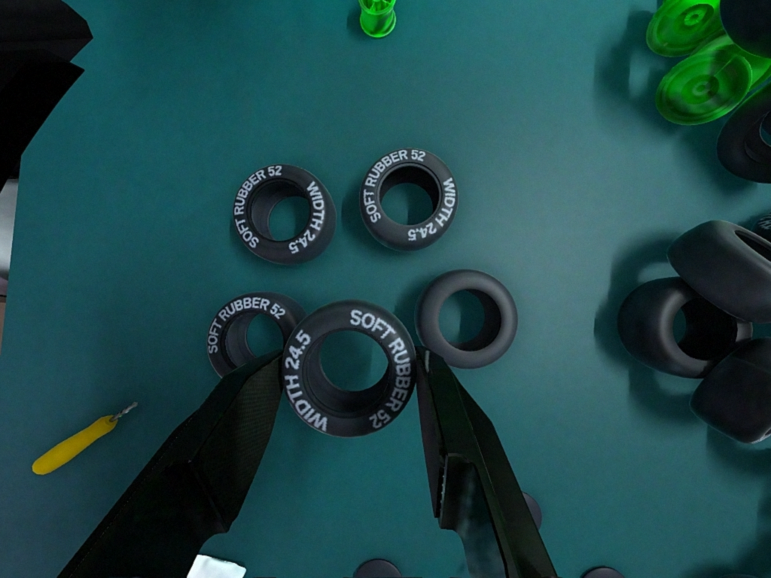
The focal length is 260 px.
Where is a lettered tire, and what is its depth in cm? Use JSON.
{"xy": [397, 384], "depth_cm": 8.8}
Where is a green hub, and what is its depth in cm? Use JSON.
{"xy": [710, 77], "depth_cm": 12.3}
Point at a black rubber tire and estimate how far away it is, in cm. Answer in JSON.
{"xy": [421, 170], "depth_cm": 14.0}
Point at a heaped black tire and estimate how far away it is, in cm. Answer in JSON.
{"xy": [690, 360], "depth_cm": 11.8}
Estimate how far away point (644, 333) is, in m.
0.123
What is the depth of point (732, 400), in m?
0.109
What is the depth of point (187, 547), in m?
0.058
